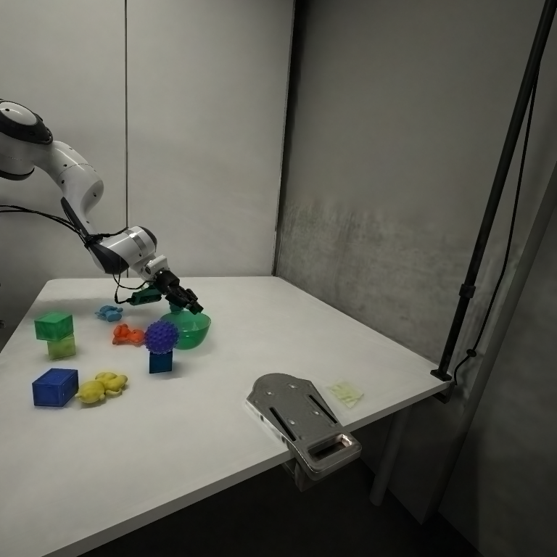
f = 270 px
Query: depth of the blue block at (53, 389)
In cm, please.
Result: 53.6 cm
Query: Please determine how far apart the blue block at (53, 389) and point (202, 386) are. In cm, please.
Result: 29.7 cm
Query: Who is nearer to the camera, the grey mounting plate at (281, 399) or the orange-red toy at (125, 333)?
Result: the grey mounting plate
